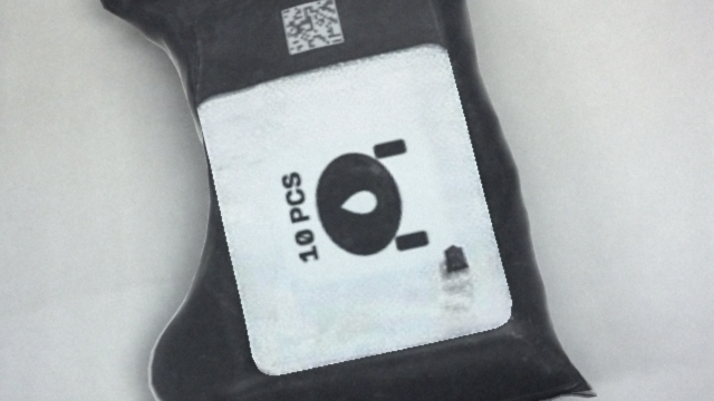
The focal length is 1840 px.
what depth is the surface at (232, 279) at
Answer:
0.381 m.
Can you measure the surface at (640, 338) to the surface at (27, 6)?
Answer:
0.161 m.
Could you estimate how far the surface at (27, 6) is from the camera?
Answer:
0.429 m.
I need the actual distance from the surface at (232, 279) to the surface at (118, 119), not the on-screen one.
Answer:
0.061 m.
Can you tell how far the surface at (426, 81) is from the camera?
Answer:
0.391 m.
